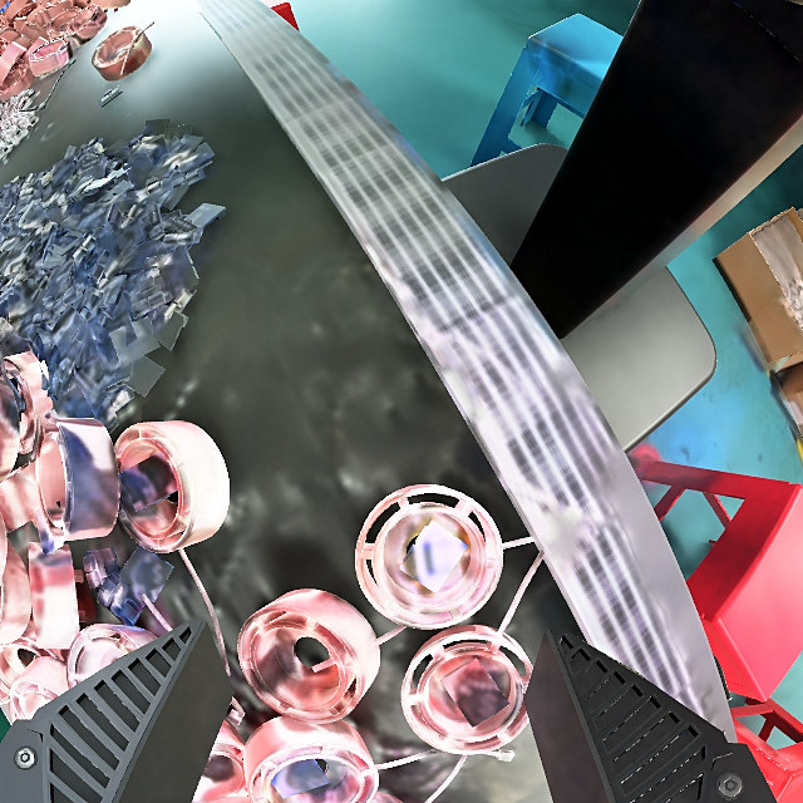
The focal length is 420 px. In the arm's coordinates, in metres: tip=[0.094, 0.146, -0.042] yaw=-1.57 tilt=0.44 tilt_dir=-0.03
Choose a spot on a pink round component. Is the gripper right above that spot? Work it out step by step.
Pink round component: at (452, 547)
Spot straight below the gripper: (383, 589)
Error right in the picture ≈ 0.026 m
Error up in the picture ≈ 0.014 m
Picture right, in the arm's axes = (cos(yaw), sin(yaw)) = (cos(-1.57), sin(-1.57)) = (0.001, -1.000)
Picture up, in the arm's axes = (-sin(yaw), cos(yaw)) = (1.000, 0.001)
Move = error right * picture right + error up * picture up = 0.026 * (0.001, -1.000) + 0.014 * (1.000, 0.001) = (0.014, -0.026) m
Target = tip + move = (0.094, 0.146) + (0.014, -0.026) = (0.108, 0.120) m
Distance to move = sqrt(0.014^2 + (-0.026)^2) = 0.030 m
Lined up (within 0.02 m)? 0.030 >= 0.02, so no
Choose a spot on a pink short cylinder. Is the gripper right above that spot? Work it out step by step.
Pink short cylinder: at (78, 439)
Spot straight below the gripper: (383, 589)
Error right in the picture ≈ -0.127 m
Error up in the picture ≈ 0.051 m
Picture right, in the arm's axes = (cos(yaw), sin(yaw)) = (cos(-1.57), sin(-1.57)) = (0.001, -1.000)
Picture up, in the arm's axes = (-sin(yaw), cos(yaw)) = (1.000, 0.001)
Move = error right * picture right + error up * picture up = -0.127 * (0.001, -1.000) + 0.051 * (1.000, 0.001) = (0.051, 0.127) m
Target = tip + move = (0.094, 0.146) + (0.051, 0.127) = (0.145, 0.273) m
Distance to move = sqrt(0.051^2 + 0.127^2) = 0.137 m
Lined up (within 0.02 m)? 0.137 >= 0.02, so no
